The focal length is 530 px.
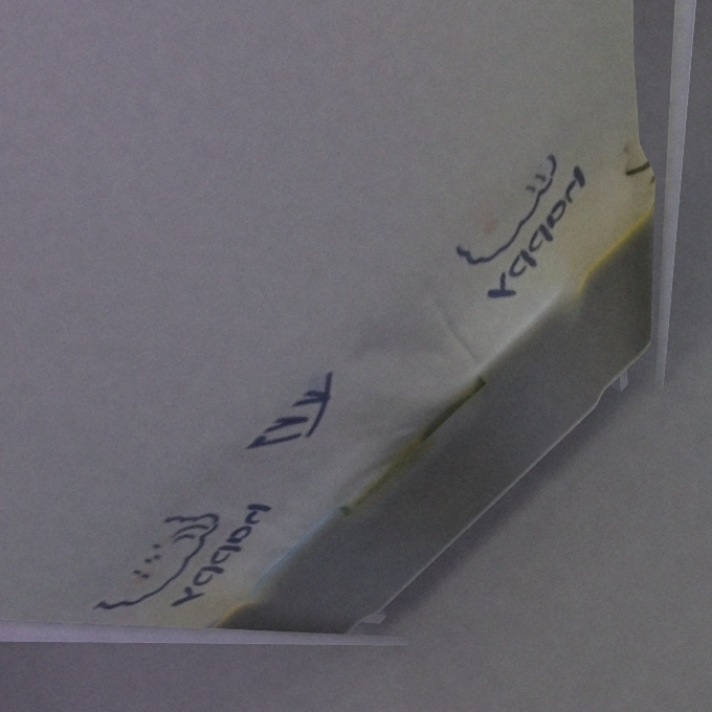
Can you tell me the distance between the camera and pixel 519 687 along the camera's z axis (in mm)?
1255

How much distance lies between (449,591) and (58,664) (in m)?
1.469

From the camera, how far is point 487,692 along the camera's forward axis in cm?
127.9

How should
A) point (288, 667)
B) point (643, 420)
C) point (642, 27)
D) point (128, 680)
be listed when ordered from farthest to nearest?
1. point (642, 27)
2. point (128, 680)
3. point (288, 667)
4. point (643, 420)

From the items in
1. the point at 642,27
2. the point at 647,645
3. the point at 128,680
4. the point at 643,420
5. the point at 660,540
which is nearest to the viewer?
the point at 647,645

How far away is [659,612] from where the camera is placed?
47.51 inches

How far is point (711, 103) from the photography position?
173.7 centimetres

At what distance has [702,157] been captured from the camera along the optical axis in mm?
1666

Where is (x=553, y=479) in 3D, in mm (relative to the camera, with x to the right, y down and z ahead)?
(534, 334, 1433)

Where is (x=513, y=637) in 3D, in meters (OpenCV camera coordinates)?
(0.391, 0.699, 1.307)

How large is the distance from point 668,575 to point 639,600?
89 mm

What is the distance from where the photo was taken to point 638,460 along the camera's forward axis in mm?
1365

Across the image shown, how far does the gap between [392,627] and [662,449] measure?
852mm

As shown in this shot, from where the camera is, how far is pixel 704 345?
1.420m

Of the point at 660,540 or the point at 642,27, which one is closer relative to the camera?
the point at 660,540

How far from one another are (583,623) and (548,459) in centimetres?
40.8

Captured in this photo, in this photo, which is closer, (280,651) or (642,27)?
(280,651)

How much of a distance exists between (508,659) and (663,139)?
64.81 inches

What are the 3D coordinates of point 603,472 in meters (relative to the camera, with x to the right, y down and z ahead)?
(0.647, 0.306, 1.386)

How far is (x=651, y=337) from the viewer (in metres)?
1.487

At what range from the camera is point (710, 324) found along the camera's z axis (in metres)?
1.437

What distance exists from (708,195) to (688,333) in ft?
1.540
